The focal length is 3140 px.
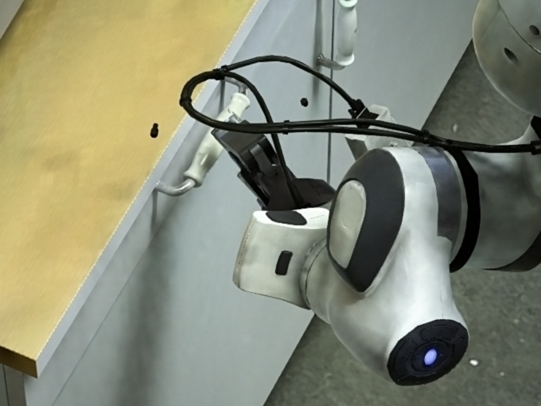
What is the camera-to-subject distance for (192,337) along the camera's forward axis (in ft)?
9.84

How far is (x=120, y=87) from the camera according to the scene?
103.90 inches

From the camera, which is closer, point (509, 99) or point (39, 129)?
point (509, 99)

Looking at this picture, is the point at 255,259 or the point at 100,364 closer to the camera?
the point at 255,259

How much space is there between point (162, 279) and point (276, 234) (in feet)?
1.19

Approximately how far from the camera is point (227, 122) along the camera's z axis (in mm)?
2391

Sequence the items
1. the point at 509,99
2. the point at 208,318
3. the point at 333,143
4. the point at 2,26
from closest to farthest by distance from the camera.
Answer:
the point at 509,99 → the point at 2,26 → the point at 208,318 → the point at 333,143

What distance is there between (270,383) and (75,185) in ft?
2.73

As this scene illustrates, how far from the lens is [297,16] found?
2.92 meters

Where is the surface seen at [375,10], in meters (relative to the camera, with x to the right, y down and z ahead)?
(0.107, -0.195, 3.191)

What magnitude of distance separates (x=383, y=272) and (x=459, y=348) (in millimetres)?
85

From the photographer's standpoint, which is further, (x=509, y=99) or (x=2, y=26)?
(x=2, y=26)

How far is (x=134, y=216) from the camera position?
259.3 cm

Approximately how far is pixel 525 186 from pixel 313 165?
0.78 meters

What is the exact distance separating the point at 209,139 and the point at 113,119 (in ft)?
0.39

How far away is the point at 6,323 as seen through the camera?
8.221ft

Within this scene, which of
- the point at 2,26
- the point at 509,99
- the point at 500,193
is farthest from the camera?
the point at 2,26

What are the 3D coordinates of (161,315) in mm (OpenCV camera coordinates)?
(-99, 103, 2869)

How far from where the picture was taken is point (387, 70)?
131.25 inches

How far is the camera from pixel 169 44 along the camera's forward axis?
2664mm

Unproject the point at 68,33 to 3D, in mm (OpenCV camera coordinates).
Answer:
(-172, -145, 2672)

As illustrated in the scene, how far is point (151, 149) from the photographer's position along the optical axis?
2603mm

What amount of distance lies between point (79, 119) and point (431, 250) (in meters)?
0.38
